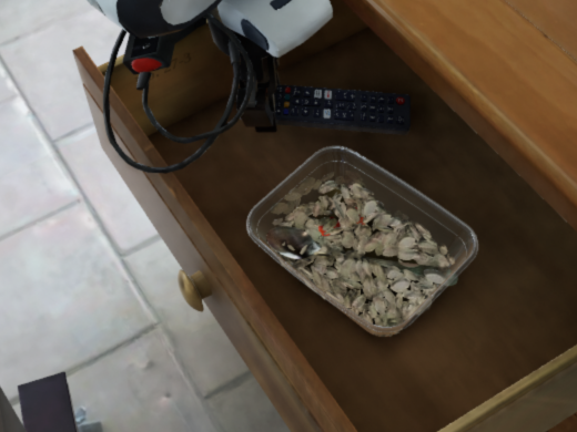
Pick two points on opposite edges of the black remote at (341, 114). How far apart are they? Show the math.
Physical span: about 4.3 cm
Opposite edges: (340, 129), (343, 89)
Apparent span = sqrt((343 - 340)^2 + (129 - 89)^2) = 40 px
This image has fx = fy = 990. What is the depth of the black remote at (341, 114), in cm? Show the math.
Distance = focal length * physical span / apparent span = 990 * 4.3 / 40 = 106.4 cm
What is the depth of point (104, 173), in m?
1.853
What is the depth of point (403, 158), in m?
1.031
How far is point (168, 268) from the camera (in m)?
1.709
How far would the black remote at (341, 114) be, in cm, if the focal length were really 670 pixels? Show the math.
Distance = focal length * physical span / apparent span = 670 * 4.3 / 40 = 72.0 cm
